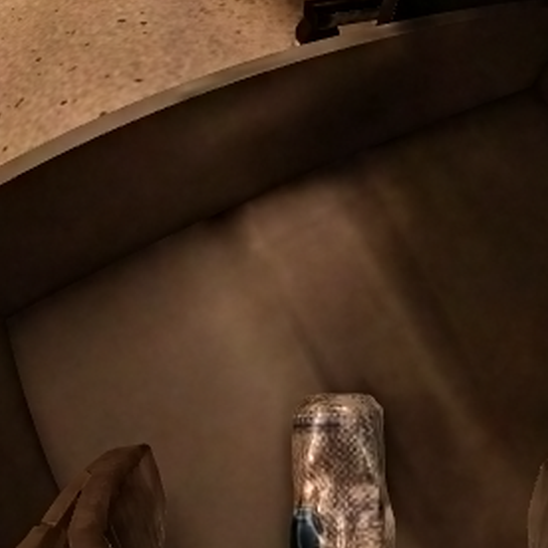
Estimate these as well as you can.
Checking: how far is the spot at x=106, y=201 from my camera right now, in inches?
9.8
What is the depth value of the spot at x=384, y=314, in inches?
11.5
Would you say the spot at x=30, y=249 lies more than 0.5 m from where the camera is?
nope
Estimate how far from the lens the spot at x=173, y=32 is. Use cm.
62.6
